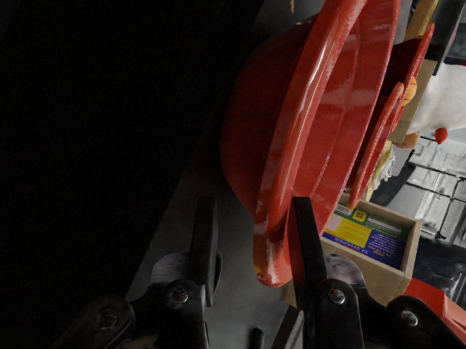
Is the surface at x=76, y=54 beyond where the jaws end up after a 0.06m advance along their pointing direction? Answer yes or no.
Yes
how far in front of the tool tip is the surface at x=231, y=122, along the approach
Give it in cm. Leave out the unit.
4.2
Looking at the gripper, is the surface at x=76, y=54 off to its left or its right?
left
